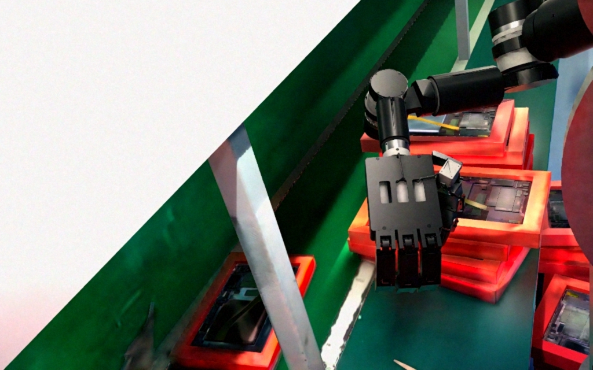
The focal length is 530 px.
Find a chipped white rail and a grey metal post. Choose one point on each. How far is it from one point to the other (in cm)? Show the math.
Chipped white rail: pixel (341, 329), depth ≈ 106.7 cm
Grey metal post: pixel (259, 214), depth ≈ 73.3 cm
Gap across the image ≈ 28.7 cm
Depth gap = 106.7 - 73.3 = 33.4 cm
Total distance = sqrt(gap across the image^2 + depth gap^2) = sqrt(28.7^2 + 33.4^2) = 44.0 cm
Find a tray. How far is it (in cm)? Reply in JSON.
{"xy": [529, 234], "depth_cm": 98.4}
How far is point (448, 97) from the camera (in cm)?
96.8
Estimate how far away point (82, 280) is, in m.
0.448
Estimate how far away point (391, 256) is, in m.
0.787
